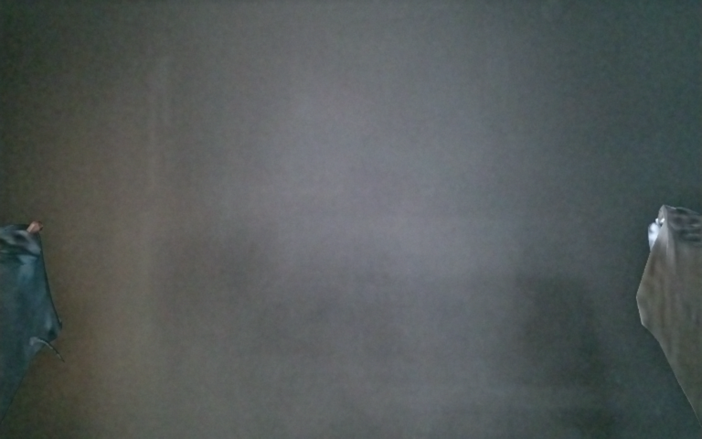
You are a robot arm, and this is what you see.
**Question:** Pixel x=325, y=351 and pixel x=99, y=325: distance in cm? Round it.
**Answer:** It comes to 3 cm.

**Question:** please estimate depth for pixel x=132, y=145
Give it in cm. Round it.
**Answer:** About 11 cm.

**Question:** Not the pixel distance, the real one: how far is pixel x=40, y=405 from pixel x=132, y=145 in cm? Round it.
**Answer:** Around 4 cm.

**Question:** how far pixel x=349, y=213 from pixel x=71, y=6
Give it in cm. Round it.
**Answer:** Around 5 cm, point to point.

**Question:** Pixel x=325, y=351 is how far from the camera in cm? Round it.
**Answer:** Around 11 cm.

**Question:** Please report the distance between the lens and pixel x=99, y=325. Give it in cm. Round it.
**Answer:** It's about 11 cm away.

